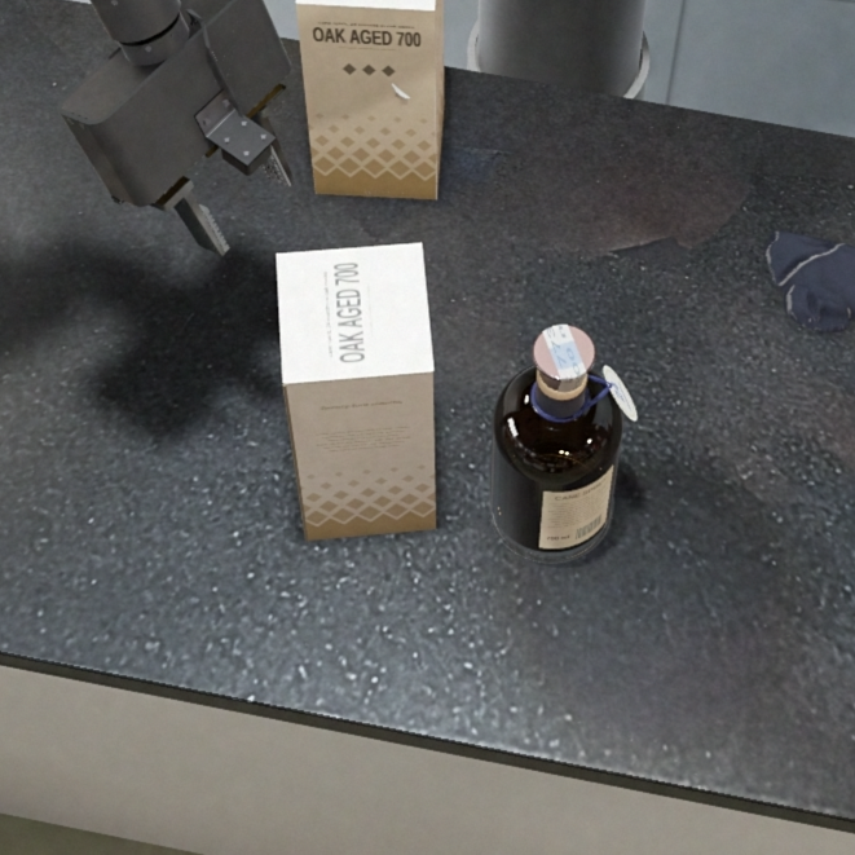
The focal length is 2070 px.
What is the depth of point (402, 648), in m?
1.516
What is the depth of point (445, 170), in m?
1.748
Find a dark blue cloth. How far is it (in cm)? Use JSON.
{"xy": [818, 287], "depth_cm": 168.5}
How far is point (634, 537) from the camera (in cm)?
157.5
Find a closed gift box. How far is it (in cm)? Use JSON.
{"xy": [338, 441], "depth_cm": 143.0}
